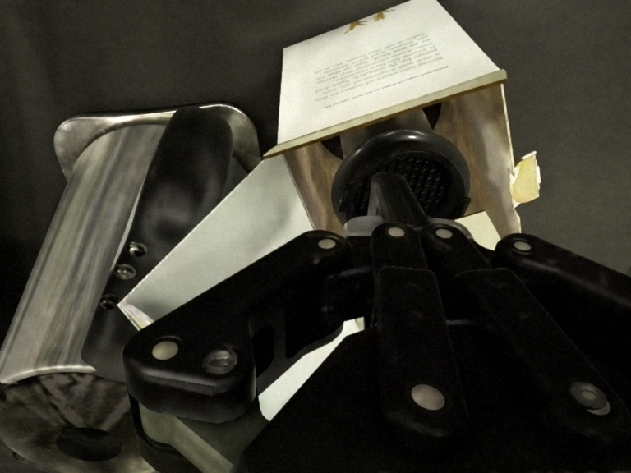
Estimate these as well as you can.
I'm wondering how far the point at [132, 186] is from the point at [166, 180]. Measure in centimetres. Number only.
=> 11.4
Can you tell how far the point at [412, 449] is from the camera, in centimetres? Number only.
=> 7.4
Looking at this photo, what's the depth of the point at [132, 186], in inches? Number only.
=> 13.3
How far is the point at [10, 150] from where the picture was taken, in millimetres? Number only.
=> 428
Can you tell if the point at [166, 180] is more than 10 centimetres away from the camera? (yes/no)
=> Yes.
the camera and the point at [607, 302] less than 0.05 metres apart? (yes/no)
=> No.
